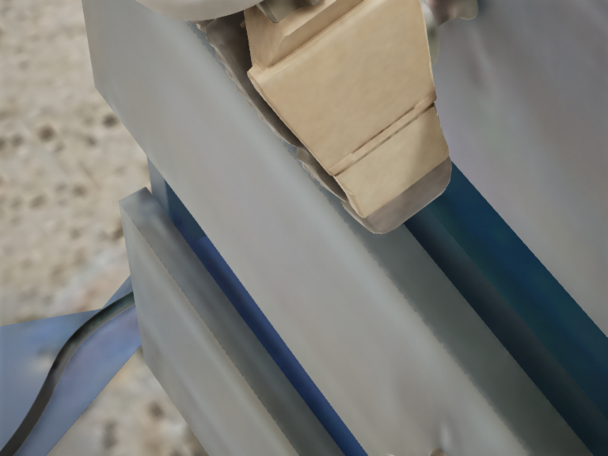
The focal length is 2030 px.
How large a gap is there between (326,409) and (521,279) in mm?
163

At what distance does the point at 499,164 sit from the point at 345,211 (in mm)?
157

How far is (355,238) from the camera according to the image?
0.76 m

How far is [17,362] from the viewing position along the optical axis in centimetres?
128.8

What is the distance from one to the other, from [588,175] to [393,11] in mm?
99

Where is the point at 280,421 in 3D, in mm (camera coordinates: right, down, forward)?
(-11, 94, 983)

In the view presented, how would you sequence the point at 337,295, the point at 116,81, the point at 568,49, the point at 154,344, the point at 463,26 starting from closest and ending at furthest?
the point at 568,49 → the point at 463,26 → the point at 337,295 → the point at 116,81 → the point at 154,344

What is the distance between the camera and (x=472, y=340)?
728mm

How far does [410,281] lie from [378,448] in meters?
0.13

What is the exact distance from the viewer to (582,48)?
0.53 metres

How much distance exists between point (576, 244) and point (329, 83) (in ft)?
0.41

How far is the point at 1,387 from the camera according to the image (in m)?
1.28

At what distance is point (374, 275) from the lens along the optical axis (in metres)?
0.76

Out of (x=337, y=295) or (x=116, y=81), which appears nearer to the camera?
(x=337, y=295)

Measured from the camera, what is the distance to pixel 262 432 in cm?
101.5

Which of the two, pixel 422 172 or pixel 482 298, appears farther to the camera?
pixel 482 298

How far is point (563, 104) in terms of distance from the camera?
0.56 m

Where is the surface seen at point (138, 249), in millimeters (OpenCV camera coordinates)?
(-88, 12, 1076)

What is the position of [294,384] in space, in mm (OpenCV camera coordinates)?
(-5, 78, 1014)

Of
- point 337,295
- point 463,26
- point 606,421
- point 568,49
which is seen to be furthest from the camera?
point 337,295

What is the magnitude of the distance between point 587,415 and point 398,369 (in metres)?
0.09

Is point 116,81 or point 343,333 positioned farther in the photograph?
point 116,81

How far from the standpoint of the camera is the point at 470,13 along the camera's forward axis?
22.77 inches
